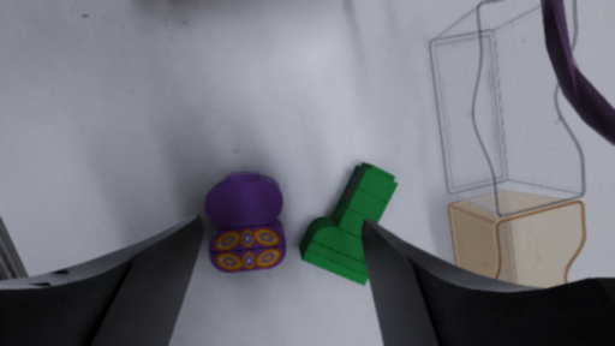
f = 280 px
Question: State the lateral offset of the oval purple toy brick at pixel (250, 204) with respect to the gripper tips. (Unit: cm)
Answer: I'd say 3.3 cm left.

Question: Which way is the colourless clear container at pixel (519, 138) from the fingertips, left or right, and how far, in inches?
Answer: About 8.6 in right.

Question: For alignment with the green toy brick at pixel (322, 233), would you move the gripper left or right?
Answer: Right, that's it.

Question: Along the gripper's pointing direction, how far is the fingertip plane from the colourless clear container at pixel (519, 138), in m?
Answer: 0.122 m or so.

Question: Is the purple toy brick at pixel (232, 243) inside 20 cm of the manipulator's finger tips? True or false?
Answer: true

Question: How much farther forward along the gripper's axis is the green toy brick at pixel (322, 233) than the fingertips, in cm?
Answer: About 4.5 cm.

